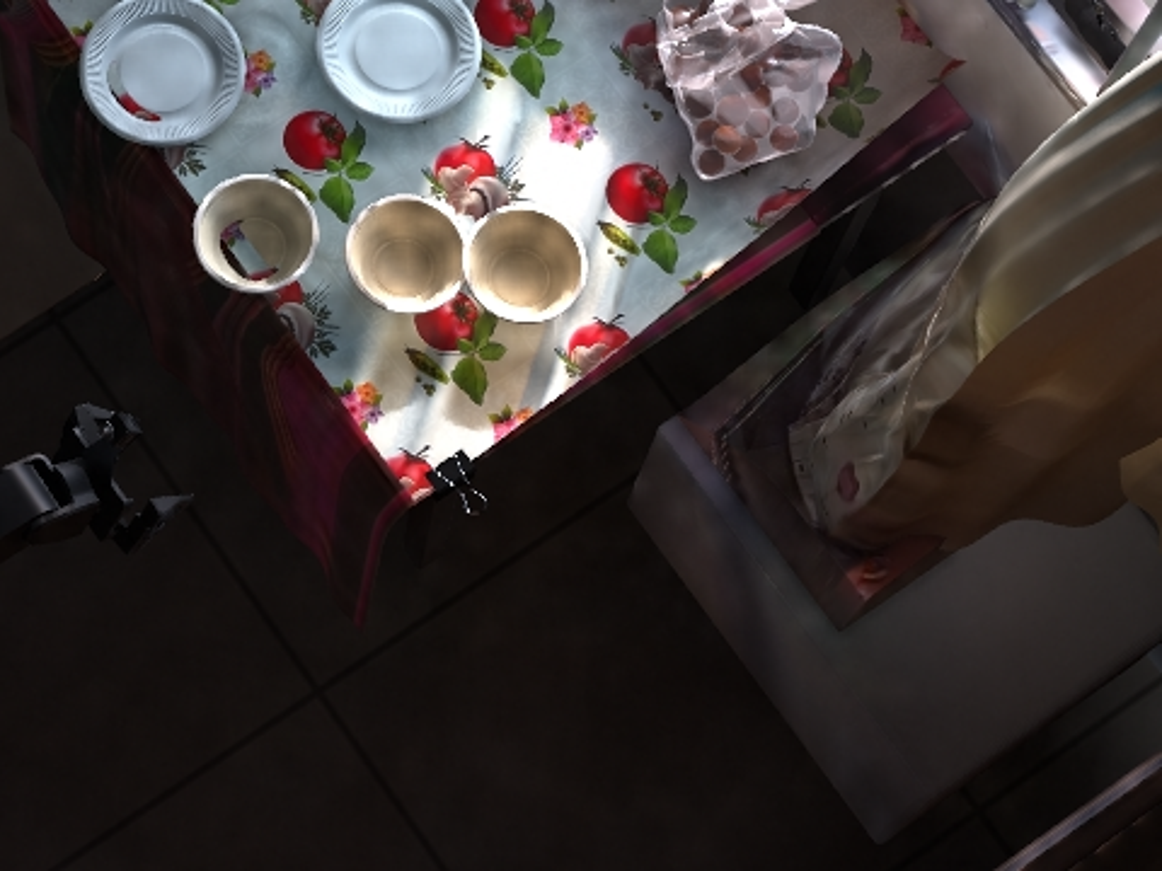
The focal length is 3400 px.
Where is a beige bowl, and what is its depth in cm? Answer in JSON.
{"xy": [420, 247], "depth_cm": 373.3}
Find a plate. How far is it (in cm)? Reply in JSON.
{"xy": [194, 54], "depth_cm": 378.5}
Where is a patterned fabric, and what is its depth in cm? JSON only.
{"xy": [831, 349], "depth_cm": 388.4}
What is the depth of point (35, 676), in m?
4.302
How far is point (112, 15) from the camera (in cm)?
378.2
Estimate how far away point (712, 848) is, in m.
4.277
